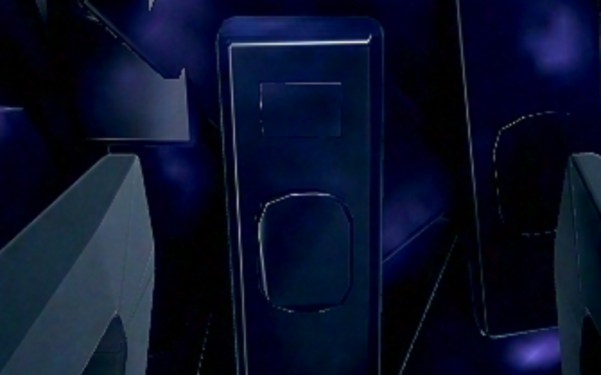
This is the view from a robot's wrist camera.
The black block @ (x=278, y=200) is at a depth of 11.6 centimetres.
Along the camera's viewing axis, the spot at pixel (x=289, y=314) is 12.4 centimetres out.
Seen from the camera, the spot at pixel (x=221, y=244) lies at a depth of 13.2 centimetres.
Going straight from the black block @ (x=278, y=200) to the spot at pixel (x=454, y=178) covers 2.3 centimetres.
